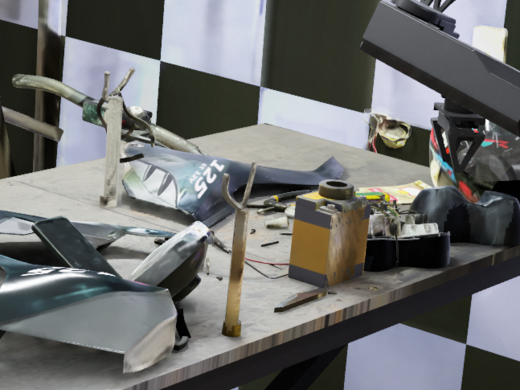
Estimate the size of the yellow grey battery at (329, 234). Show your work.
Real span ≈ 14.0 cm
Endpoints: (324, 288), (333, 199)
Apparent span = √((333 - 324)² + (288 - 199)²) = 89 px
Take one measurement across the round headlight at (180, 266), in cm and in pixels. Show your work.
Real span ≈ 7.9 cm
Endpoints: (160, 246), (198, 284)
Apparent span = √((198 - 160)² + (284 - 246)²) = 54 px
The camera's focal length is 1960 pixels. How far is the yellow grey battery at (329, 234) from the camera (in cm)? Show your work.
Distance = focal length · real span / apparent span = 1960 · 14.0 / 89 = 308.3 cm
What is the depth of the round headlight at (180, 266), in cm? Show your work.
Distance = focal length · real span / apparent span = 1960 · 7.9 / 54 = 286.7 cm
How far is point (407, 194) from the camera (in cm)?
363.5
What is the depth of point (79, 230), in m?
3.050
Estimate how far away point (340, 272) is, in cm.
308.0
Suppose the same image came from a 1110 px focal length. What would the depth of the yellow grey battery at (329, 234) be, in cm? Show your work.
Distance = focal length · real span / apparent span = 1110 · 14.0 / 89 = 174.6 cm
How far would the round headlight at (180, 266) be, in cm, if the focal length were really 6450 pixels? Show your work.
Distance = focal length · real span / apparent span = 6450 · 7.9 / 54 = 943.6 cm
